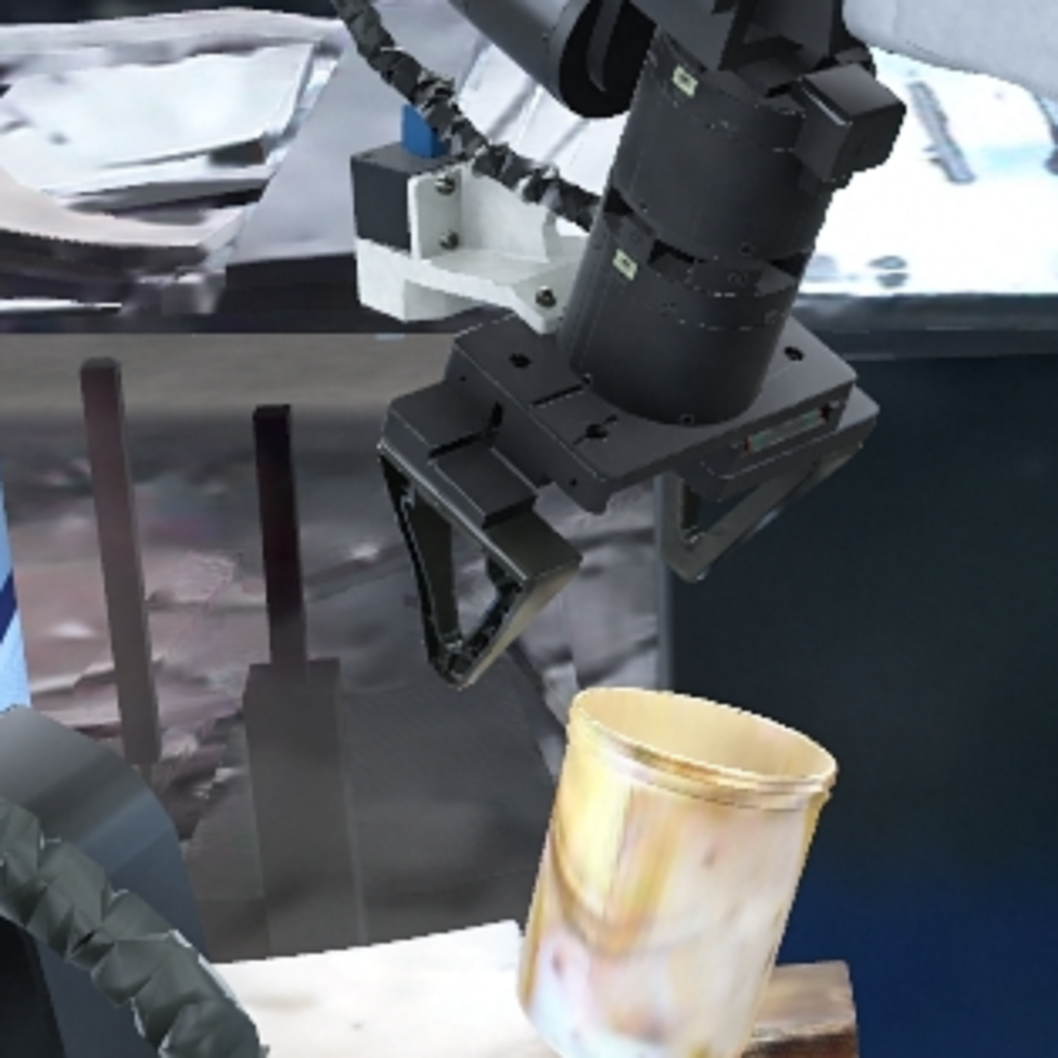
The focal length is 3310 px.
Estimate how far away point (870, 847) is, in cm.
253.7
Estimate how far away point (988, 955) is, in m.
2.583
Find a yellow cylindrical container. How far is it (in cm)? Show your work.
Location: (709, 860)
Opposite edges: (542, 859), (788, 910)
Span in pixels = sqrt((788 - 542)**2 + (910 - 859)**2) = 251 px
Real span ~ 8.7 cm
Depth = focal length * real span / span in pixels = 3310 * 8.7 / 251 = 114.7 cm
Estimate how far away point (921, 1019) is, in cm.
259.1
